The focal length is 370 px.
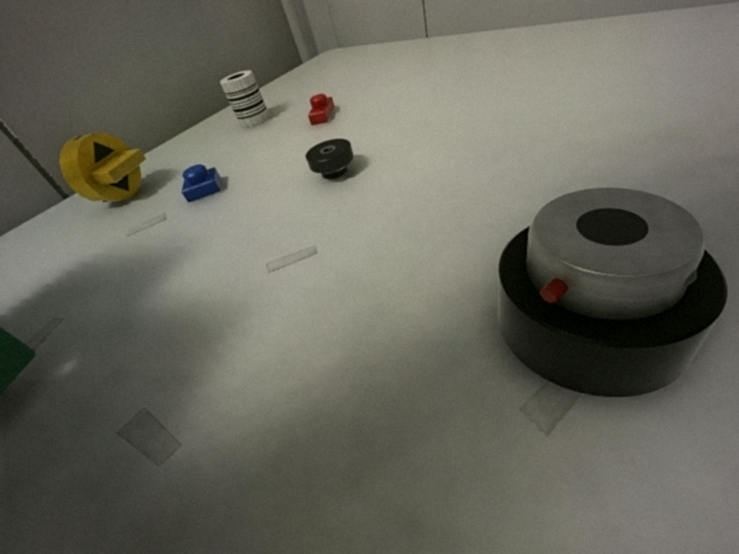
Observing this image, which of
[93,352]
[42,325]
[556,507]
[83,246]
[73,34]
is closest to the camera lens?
[556,507]

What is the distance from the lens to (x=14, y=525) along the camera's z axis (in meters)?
0.13

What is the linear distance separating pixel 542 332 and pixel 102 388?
0.19 meters

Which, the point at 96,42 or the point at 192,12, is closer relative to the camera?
the point at 96,42

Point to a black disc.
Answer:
(330, 158)

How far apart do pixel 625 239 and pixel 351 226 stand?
0.14 m

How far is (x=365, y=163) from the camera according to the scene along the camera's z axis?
10.78 inches

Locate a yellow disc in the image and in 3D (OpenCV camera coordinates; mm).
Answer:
[103,161], at (-221, -96, 309)

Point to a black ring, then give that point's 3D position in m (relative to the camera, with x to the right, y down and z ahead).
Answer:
(619, 314), at (0.069, 0.010, 0.103)

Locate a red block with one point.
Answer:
(324,111)

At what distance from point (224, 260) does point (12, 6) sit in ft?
1.07

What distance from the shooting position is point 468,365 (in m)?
0.14

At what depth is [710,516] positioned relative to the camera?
0.301ft

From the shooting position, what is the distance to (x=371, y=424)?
0.13 meters

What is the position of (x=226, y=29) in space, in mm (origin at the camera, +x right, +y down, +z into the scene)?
(-182, -316, 475)

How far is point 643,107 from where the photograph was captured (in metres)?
0.24

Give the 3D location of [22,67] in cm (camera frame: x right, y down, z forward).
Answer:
(-31.1, -18.8, 33.4)

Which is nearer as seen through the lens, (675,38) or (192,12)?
(675,38)

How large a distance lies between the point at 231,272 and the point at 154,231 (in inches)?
4.10

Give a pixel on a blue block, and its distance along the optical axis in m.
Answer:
(196, 176), 0.287 m

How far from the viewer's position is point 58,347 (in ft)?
0.66

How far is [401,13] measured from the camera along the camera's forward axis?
504 millimetres
